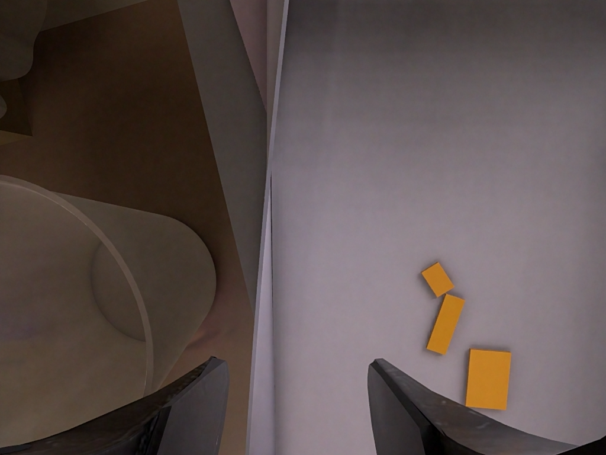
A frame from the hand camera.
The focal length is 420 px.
Measure how far the spot at (439, 429) and the spot at (337, 101) are from each other. Report lengths in centimetres.
18.0
Measure how far the spot at (149, 109) and the spot at (104, 282) are from each other. Report lengths in centimetres.
31.5
Measure how far the spot at (354, 163) and the spot at (28, 109) are from each other. Report lengths in centimetres.
75.0
the camera and the spot at (149, 109) more than 40cm apart? (yes/no)
Yes
How far back from the lens is the spot at (160, 160) (centimetres)?
72.7
Which is nearer to the camera, would you say: the spot at (337, 101) or the spot at (439, 429)?
spot at (439, 429)
Compute the depth of the spot at (354, 163) in camera coordinates. Report lengths in centimetres.
22.2
